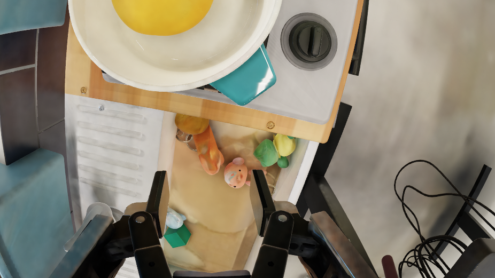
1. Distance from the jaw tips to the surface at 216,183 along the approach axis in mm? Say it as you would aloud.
One hundred sixty-seven millimetres
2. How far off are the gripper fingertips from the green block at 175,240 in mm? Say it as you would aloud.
Two hundred seventy-nine millimetres
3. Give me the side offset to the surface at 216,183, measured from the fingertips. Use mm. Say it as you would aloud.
Right by seven millimetres
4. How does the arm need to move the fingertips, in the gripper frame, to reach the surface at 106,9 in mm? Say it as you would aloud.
Left by seventy-five millimetres; up by one hundred seven millimetres; forward by fifty-six millimetres
